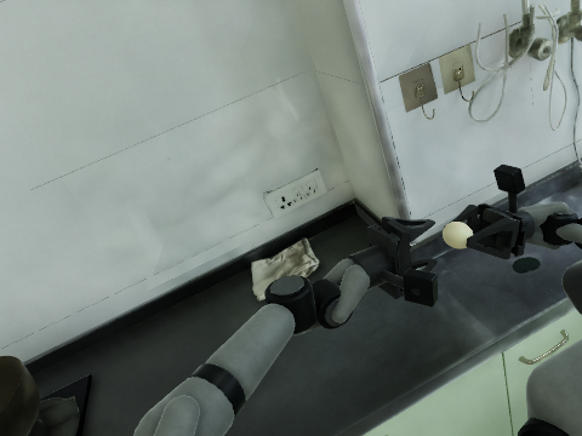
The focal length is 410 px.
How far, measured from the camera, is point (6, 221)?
900 mm

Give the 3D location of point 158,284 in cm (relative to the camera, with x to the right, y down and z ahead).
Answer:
(-32.6, 16.4, 105.5)

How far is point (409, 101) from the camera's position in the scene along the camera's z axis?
71.4 cm

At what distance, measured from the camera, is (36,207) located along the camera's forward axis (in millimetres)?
904

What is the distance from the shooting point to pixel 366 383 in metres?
0.687

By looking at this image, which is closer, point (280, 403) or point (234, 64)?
point (280, 403)

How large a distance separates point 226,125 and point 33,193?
412 millimetres

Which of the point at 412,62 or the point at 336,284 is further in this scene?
the point at 412,62

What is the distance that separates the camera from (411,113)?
2.384 ft

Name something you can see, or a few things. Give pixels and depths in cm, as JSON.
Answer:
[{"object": "pale egg", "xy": [458, 233], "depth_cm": 63.7}]

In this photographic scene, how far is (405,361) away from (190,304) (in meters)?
0.571

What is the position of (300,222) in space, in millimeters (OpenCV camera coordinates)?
(26, 11, 1094)

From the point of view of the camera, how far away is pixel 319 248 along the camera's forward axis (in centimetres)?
105.0

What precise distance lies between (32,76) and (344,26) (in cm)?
58.1

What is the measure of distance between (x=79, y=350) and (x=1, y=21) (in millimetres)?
727

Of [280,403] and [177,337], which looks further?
[177,337]

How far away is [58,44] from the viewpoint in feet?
2.607

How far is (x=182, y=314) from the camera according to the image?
1032 millimetres
